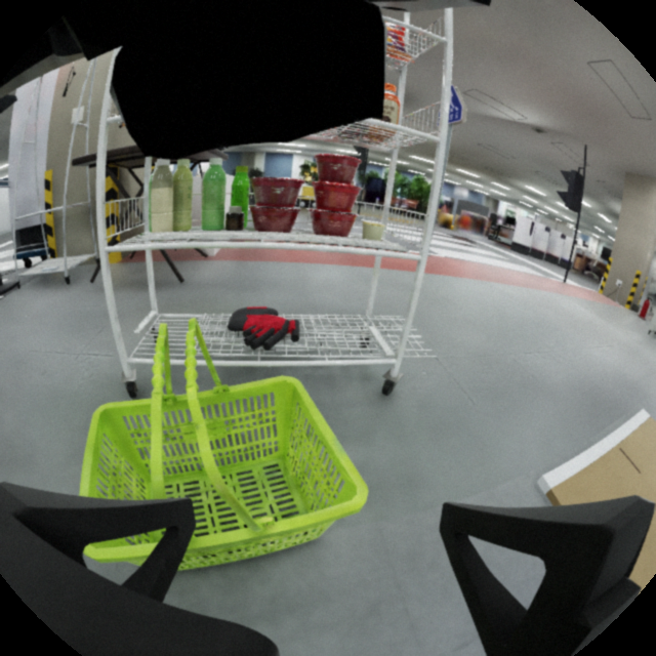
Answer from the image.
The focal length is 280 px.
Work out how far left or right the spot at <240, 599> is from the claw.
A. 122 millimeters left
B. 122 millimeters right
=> A
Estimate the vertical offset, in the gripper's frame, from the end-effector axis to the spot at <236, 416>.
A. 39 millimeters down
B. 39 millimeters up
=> A
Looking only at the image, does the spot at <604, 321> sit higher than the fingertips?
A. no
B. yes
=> B
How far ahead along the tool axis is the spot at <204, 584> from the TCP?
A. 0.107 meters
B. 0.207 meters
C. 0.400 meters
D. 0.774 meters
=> B
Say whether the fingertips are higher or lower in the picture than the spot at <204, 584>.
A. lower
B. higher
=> B
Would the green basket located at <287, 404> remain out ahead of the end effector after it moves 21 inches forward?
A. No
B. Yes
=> A
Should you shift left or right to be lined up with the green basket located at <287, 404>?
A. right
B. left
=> B
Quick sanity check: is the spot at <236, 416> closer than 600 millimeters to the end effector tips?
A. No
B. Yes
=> B
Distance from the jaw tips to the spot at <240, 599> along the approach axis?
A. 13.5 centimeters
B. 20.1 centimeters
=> B
